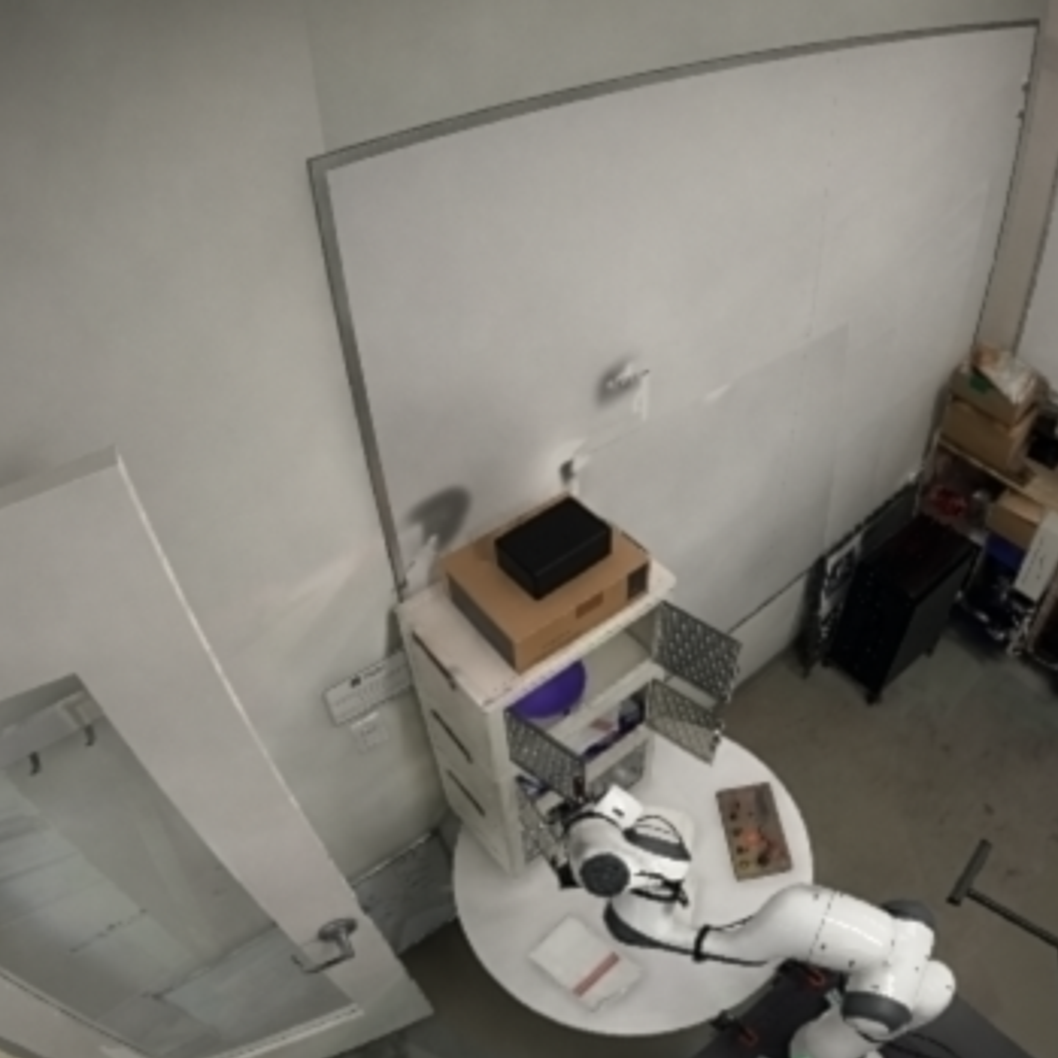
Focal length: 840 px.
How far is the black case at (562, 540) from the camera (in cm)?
150.1
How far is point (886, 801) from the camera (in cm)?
268.6
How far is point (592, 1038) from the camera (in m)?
2.106
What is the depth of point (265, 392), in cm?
120.3
